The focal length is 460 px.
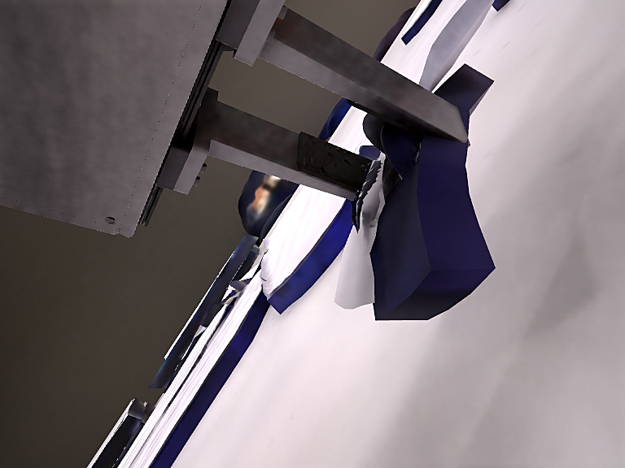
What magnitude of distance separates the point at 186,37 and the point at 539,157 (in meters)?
0.190

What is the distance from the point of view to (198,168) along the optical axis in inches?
6.89

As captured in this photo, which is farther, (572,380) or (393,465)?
(393,465)

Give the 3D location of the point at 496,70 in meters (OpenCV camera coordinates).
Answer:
(0.158, -0.140, 0.397)

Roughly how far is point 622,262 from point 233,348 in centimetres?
57.2

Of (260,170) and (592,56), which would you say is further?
(592,56)

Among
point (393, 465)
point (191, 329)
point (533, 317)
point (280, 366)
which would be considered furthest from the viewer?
point (191, 329)

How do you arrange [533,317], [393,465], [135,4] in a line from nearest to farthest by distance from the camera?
[135,4] < [533,317] < [393,465]

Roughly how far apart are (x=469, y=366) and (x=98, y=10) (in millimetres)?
179

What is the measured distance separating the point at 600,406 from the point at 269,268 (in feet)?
2.069

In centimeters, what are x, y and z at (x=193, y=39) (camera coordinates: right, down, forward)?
(-3.4, -5.5, 13.0)

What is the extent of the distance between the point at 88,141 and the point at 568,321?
0.573ft

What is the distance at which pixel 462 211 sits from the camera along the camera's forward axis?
150mm

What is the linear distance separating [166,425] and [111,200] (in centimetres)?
65.0

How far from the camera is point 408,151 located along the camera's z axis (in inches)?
6.57

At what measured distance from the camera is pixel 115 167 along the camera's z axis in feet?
0.556

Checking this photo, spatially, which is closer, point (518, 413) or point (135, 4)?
point (135, 4)

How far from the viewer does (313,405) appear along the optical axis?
312 millimetres

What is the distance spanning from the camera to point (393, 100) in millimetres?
163

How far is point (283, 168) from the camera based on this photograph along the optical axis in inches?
7.32

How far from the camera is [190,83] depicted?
142mm

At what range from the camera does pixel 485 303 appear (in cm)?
20.6

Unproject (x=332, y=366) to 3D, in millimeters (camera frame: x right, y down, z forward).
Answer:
(14, 93, 324)
